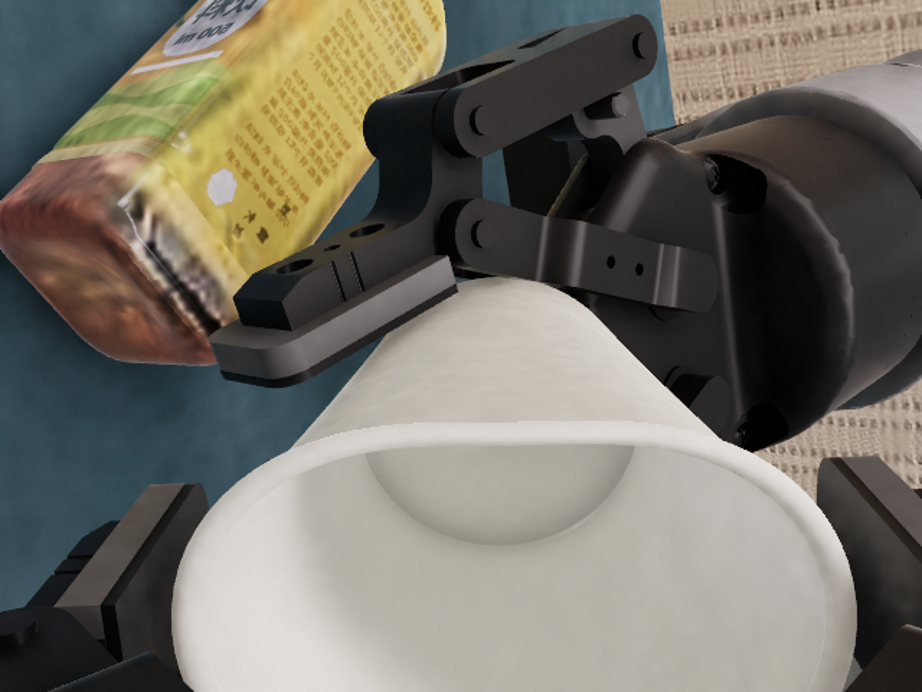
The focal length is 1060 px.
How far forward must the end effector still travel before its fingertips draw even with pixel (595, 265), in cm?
about 4.9 cm
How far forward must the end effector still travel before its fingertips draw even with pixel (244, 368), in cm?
about 1.3 cm
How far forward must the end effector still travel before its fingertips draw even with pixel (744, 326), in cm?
about 8.9 cm
